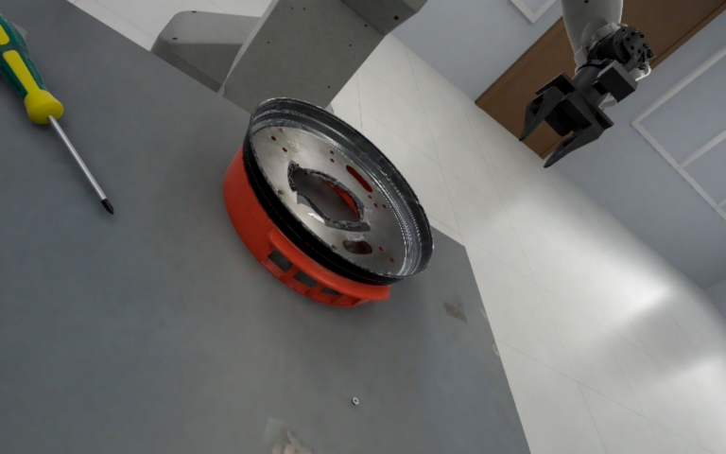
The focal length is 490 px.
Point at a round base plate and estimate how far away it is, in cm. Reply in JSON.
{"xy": [371, 179], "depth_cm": 62.5}
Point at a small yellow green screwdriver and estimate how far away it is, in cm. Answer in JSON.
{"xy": [17, 61], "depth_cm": 38.6}
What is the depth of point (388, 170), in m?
0.622
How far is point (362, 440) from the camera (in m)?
0.410
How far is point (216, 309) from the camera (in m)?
0.395
